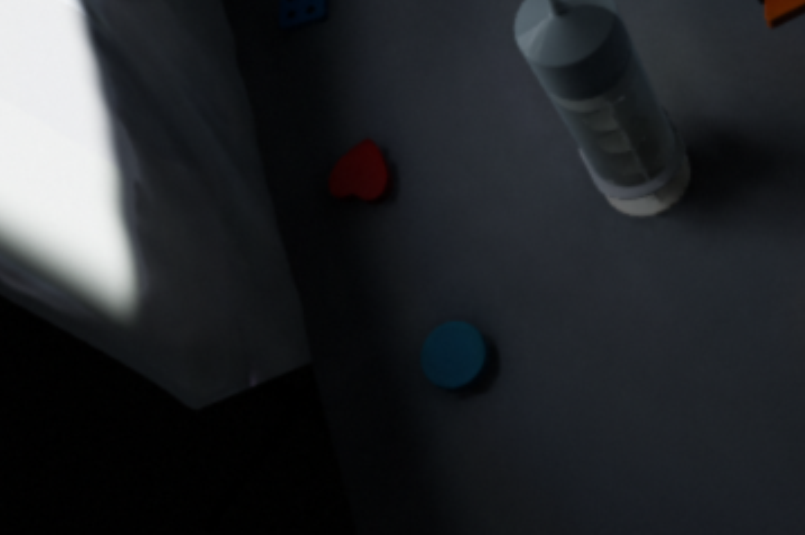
Prompt: How much distance separates the camera from the red heart block seen at 365,162?
[A] 209.7 cm [B] 148.7 cm [C] 105.4 cm
Response: [C] 105.4 cm

Prompt: How wide should I open the fingers to get around the red heart block seen at 365,162?
[A] 5.4 cm [B] 8.2 cm
Response: [A] 5.4 cm

Prompt: How much is the width of the blue round block seen at 450,363?
[A] 2.8 cm [B] 5.4 cm
Response: [B] 5.4 cm

Prompt: What depth does the camera see the syringe at?
[A] 37.3 cm [B] 77.9 cm
Response: [B] 77.9 cm

Prompt: Which one is closer to the lens, the blue round block seen at 450,363 or the blue square block seen at 309,10, in this image?
[A] the blue round block [B] the blue square block
Response: [A] the blue round block

